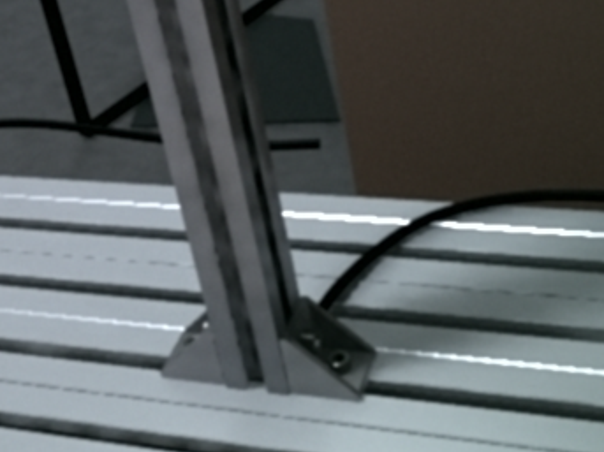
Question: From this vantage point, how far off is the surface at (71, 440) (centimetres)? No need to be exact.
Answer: 57

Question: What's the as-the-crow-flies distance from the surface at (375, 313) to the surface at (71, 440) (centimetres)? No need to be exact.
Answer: 14

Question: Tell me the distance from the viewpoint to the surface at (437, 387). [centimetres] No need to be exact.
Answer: 56

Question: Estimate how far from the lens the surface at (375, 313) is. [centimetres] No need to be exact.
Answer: 61

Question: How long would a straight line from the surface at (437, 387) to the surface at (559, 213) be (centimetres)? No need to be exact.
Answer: 12

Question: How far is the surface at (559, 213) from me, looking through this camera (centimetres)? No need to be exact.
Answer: 64

